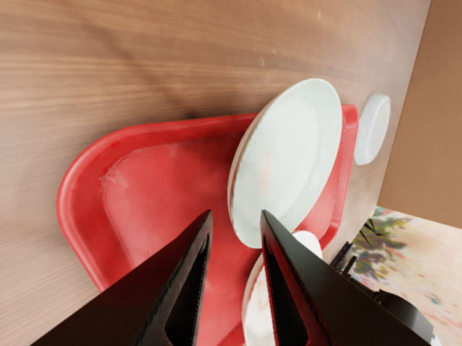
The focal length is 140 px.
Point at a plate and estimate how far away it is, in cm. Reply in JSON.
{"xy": [369, 124], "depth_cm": 31.4}
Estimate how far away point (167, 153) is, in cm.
10.6
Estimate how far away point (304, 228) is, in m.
0.277
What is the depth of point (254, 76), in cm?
13.7
